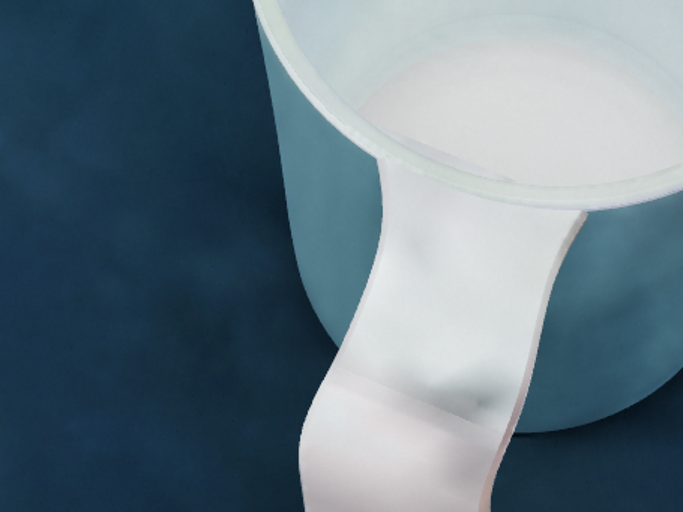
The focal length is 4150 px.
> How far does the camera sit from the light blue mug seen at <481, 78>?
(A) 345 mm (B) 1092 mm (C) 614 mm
(C) 614 mm
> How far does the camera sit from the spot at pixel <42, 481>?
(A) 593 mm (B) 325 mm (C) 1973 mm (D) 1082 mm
(A) 593 mm
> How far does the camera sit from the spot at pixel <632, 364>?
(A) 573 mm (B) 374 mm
(A) 573 mm
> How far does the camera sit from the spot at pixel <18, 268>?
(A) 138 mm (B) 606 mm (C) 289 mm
(B) 606 mm
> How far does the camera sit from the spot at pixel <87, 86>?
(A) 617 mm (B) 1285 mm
(A) 617 mm
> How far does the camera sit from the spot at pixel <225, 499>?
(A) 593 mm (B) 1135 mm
(A) 593 mm
